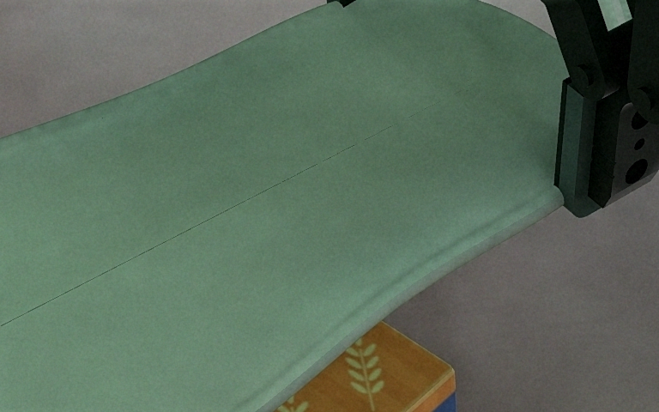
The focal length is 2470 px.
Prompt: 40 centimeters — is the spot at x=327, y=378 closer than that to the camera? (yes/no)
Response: No.

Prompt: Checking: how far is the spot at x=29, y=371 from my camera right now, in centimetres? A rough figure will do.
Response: From where the picture was taken, the spot at x=29, y=371 is about 50 centimeters away.

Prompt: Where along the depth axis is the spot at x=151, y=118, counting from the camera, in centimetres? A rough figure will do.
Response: Relative to the camera, the spot at x=151, y=118 sits at a depth of 55 centimeters.

